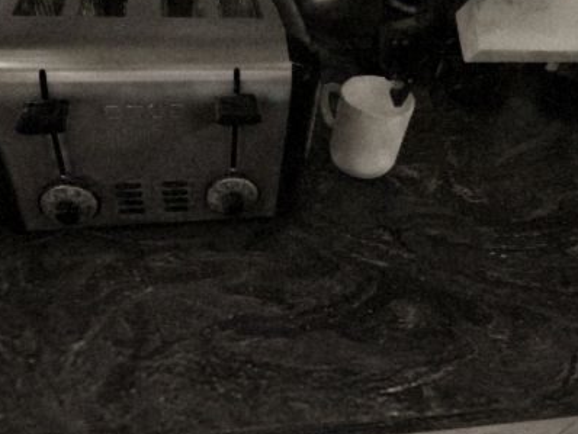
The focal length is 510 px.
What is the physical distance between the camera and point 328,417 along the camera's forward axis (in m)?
0.39

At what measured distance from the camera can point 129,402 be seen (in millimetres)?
377

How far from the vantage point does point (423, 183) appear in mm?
577

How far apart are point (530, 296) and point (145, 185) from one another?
14.24 inches

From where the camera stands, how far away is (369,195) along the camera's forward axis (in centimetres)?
55.4

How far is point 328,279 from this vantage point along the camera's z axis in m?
0.47

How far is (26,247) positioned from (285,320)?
24.0 centimetres

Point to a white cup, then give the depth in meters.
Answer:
[360, 99], 0.575 meters

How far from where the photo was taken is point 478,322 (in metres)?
0.46

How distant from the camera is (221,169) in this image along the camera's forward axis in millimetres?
439

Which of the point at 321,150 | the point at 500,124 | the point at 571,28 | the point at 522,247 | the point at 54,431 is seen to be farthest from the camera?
the point at 500,124

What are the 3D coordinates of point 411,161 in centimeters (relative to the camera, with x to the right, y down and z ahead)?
(14.3, -6.6, 60.1)

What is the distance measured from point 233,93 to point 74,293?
0.21 m

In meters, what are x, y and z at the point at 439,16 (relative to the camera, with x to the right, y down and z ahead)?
(0.122, -0.163, 0.405)

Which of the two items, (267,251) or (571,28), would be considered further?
(267,251)

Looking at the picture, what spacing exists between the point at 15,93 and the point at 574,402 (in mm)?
488

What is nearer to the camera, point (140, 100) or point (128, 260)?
point (140, 100)

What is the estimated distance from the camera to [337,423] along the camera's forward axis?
1.286 ft
